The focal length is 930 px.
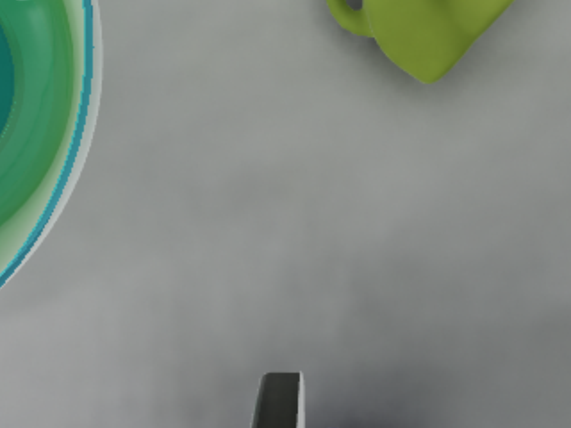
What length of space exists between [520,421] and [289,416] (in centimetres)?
15.3

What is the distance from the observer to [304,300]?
0.28 meters

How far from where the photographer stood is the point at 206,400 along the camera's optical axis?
0.918ft

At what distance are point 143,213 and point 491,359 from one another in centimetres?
11.2

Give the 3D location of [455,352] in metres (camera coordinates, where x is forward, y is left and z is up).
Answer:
(0.274, -0.051, -0.041)

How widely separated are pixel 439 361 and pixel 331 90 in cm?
8.6

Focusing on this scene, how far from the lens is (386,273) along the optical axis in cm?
27.5

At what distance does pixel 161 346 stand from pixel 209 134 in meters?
0.07

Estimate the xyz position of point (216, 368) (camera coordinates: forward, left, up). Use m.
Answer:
(0.279, 0.020, -0.046)

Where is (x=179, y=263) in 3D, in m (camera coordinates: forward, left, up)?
(0.279, 0.031, -0.015)

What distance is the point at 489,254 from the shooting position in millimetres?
273

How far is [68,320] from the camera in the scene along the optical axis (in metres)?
0.28

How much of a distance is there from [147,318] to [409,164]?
0.09 meters

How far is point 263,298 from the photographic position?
278mm

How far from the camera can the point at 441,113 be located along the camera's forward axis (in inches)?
10.72

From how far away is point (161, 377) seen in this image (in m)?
0.28

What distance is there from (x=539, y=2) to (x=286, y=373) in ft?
0.53

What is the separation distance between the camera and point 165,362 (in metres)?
0.28
